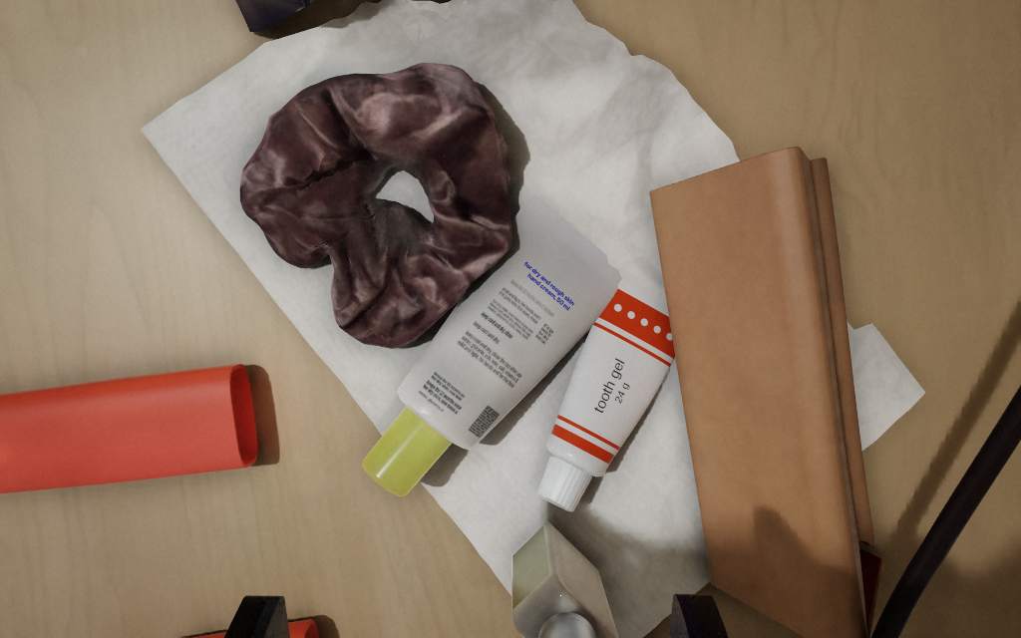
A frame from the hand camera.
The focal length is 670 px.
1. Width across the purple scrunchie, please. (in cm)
9.4 cm
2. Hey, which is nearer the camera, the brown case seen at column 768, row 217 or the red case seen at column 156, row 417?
The brown case
